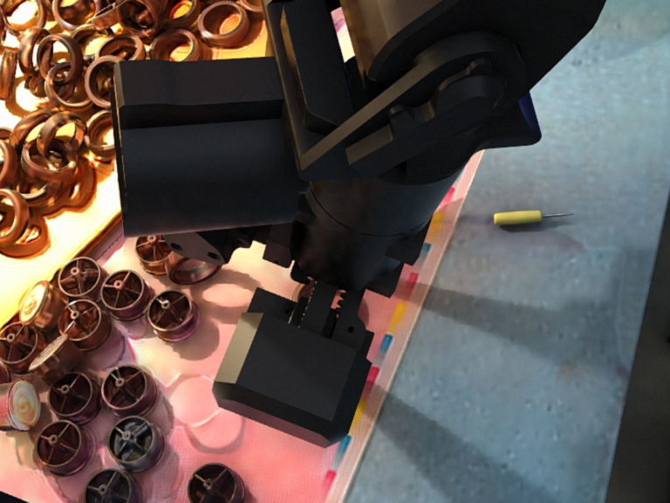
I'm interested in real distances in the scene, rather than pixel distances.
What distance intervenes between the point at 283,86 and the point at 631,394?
0.950m

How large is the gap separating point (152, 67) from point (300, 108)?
0.050 meters

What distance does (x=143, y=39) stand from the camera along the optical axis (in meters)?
0.624

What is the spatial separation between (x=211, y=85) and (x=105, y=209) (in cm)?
28.2

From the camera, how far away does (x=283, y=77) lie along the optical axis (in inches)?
12.10

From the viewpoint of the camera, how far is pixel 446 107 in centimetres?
26.8

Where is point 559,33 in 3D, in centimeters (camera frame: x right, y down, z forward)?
(6.4, -6.2, 26.9)

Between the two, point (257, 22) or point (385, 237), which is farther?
point (257, 22)

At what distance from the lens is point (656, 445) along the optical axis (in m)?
1.115

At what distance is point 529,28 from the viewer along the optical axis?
0.868 ft

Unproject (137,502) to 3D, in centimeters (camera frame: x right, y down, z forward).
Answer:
(-10.2, 13.0, 48.1)

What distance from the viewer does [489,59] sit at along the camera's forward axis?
10.31 inches

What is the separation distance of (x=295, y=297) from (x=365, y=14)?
0.872 ft

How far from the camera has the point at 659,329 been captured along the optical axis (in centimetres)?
118.2

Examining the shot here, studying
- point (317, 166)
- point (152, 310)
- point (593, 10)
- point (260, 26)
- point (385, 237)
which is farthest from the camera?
point (260, 26)

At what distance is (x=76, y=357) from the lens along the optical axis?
51.0 centimetres
